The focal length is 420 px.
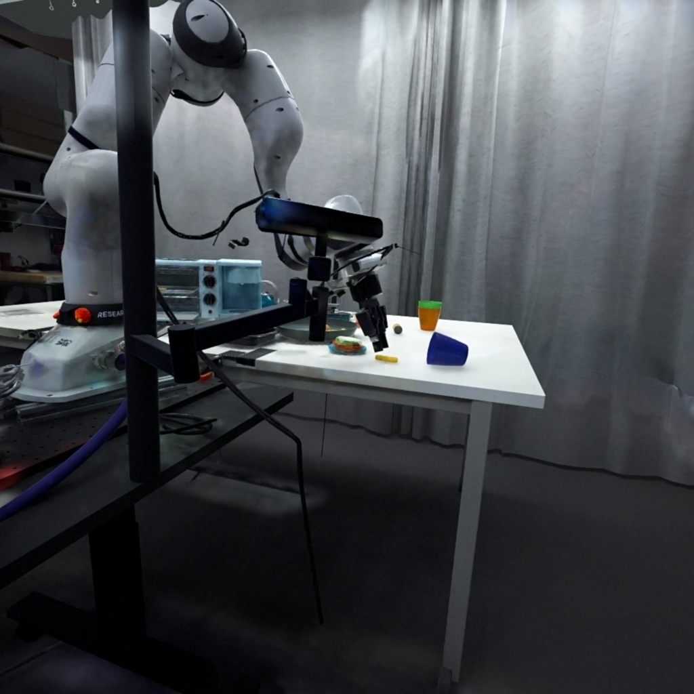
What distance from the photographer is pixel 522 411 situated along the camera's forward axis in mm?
2087

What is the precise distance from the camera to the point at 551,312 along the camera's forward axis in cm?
196.0

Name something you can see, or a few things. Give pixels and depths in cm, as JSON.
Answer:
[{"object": "blue cup", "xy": [441, 348], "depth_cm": 92.5}]

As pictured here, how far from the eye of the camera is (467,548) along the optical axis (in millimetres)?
884

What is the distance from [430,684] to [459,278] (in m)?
1.608

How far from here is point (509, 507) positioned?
1702mm

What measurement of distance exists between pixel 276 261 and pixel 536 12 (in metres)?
1.668

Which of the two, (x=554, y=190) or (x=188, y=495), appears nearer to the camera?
(x=188, y=495)

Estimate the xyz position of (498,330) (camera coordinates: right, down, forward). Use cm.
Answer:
(54.6, -6.0, 150.0)

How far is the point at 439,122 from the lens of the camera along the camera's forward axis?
6.308 ft

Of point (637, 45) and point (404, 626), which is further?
point (637, 45)

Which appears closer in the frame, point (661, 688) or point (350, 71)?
point (661, 688)

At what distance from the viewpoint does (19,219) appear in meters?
0.964

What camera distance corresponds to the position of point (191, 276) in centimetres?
144.3

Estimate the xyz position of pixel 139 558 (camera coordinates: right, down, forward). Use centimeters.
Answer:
(-42.7, 43.4, 85.5)

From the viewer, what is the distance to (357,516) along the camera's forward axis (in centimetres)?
160.2

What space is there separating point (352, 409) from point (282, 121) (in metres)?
1.786

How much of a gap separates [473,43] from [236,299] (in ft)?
5.213
